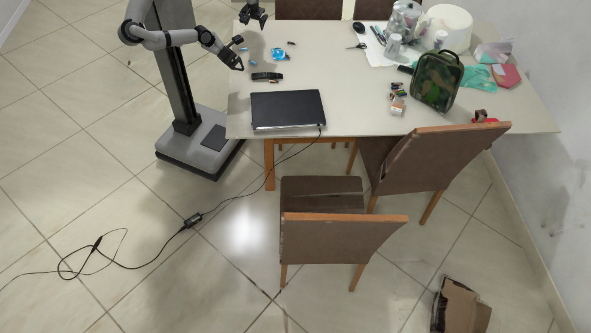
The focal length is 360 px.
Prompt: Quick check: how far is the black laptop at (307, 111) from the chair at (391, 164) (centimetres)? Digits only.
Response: 47

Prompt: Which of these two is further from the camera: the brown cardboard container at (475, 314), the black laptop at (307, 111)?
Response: brown cardboard container

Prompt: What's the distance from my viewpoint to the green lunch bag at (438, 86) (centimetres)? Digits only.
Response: 171

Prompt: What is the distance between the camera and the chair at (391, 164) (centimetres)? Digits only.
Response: 169

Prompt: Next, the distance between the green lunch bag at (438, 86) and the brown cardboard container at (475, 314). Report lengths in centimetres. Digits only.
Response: 126

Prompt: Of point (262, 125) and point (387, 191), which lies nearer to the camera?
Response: point (262, 125)

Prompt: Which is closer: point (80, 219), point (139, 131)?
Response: point (80, 219)

